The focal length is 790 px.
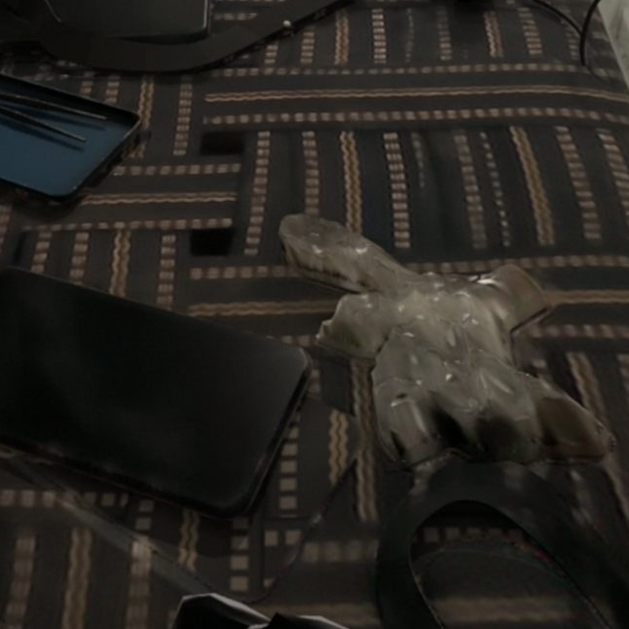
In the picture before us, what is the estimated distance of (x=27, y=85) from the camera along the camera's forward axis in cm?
47.9

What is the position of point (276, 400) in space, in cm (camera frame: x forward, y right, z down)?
(32.1, -1.5, 3.5)

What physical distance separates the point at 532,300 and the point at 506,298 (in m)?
0.01

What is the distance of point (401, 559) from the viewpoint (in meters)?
0.28

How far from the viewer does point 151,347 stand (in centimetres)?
33.9

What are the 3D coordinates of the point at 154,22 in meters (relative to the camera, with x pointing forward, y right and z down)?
(0.512, -0.102, -0.184)

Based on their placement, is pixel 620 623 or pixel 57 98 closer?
pixel 620 623

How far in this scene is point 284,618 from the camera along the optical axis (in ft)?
0.70

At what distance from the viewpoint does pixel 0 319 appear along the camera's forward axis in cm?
34.9

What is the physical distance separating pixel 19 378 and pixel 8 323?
0.111 feet

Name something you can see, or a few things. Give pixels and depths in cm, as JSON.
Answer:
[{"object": "black smartphone", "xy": [85, 351], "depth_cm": 33.7}, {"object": "dark grey strap", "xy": [54, 39], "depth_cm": 49.8}]

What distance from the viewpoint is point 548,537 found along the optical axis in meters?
0.29

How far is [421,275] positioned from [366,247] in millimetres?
30

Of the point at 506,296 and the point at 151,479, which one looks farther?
the point at 506,296

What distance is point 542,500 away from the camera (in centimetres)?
29.6

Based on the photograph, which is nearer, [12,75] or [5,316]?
[5,316]

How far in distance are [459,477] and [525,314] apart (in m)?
0.10

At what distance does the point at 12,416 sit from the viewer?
31.3 cm
